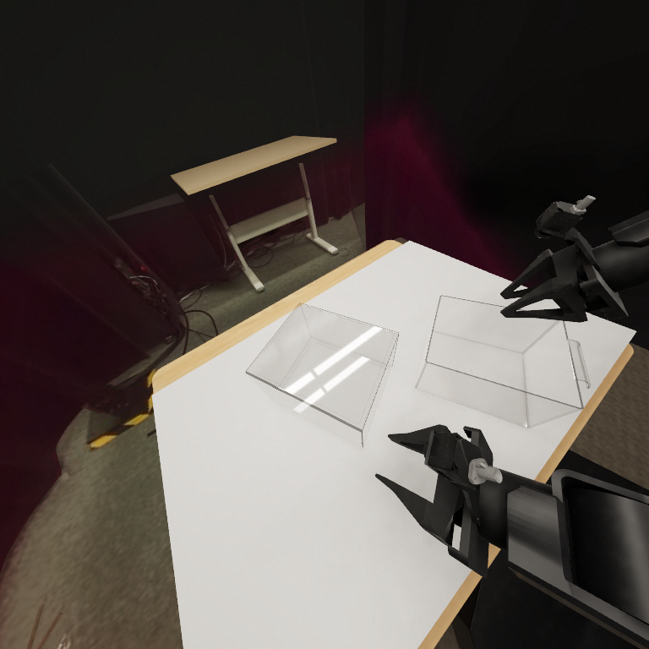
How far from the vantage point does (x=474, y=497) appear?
161mm

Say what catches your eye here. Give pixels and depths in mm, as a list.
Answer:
- clear plastic case [318,362]: 303 mm
- clear plastic container [535,392]: 314 mm

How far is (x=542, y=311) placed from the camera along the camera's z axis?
28.7cm

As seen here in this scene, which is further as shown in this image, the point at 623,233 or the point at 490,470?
the point at 623,233

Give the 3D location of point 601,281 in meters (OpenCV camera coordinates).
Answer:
(0.293, -0.045, 0.220)

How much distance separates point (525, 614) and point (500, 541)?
0.677 meters

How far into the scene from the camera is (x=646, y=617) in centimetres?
10.7

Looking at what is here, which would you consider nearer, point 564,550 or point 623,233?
point 564,550

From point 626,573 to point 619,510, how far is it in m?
0.031

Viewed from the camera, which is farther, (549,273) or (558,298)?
(549,273)

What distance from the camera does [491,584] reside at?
1.674 feet

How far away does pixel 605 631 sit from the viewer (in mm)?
449

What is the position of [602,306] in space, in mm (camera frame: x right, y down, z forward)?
(333, -22, 249)

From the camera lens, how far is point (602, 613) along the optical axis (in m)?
0.115

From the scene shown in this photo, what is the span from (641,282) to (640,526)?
0.241m

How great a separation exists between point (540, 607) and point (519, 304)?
2.434 feet

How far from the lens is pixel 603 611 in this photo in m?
0.115

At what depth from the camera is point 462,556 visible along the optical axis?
0.152 m
